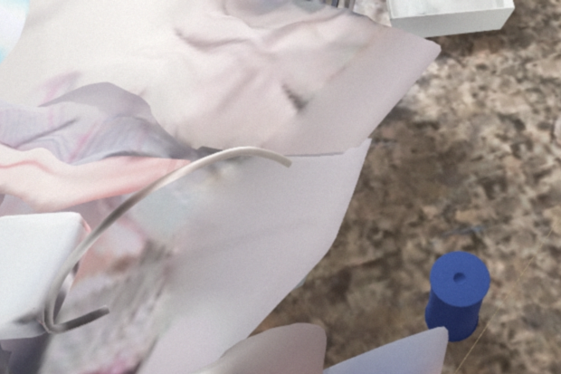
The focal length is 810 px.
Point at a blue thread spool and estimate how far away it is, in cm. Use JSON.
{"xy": [466, 284], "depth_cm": 40.4}
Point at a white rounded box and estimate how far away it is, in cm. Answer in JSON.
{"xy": [25, 292], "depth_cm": 35.2}
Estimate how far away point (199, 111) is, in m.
0.45
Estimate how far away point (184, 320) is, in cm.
38.0
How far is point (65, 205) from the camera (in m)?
0.39
